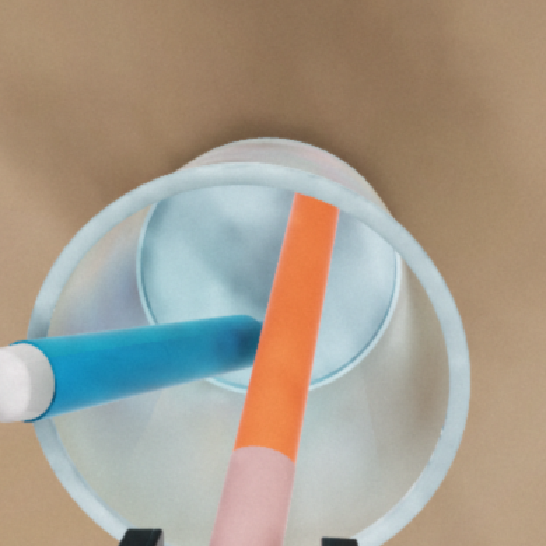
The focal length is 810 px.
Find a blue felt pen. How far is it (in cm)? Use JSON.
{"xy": [206, 350], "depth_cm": 19.1}
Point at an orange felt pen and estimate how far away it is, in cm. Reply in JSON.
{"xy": [283, 380], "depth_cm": 18.7}
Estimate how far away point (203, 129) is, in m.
0.245
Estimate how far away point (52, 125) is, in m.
0.249
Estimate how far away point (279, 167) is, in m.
0.148
